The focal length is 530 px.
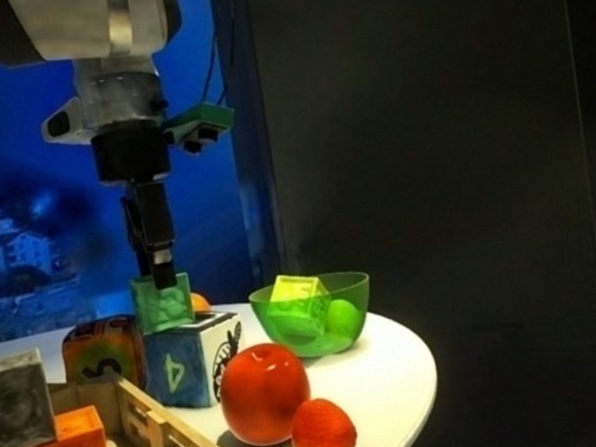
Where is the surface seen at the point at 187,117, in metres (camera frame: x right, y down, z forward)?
(-0.113, -0.107, 0.532)

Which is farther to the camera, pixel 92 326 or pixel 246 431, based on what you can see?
pixel 92 326

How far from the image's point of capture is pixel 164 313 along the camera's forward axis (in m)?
0.531

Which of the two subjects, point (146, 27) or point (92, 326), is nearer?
point (146, 27)

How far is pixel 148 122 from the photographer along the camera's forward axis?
53.0 centimetres

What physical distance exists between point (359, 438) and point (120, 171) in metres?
0.325

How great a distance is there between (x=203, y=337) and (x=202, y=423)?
7.8cm

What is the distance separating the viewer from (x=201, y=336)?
1.675 ft

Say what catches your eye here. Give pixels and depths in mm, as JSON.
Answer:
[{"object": "green bowl", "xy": [346, 319], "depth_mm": 602}, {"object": "green toy block", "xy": [170, 303], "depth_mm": 533}, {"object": "red toy apple", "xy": [265, 374], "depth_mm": 408}]

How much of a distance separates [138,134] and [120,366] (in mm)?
254

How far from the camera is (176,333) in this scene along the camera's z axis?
1.710 feet

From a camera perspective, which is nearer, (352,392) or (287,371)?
(287,371)

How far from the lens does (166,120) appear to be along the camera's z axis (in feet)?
1.805

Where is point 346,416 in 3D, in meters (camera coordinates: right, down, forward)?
(0.034, 0.135, 0.371)

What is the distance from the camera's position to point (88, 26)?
1.385 feet

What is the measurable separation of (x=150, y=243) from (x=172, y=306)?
8.7 centimetres

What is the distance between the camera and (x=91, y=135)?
561mm

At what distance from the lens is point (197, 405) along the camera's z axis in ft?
1.696
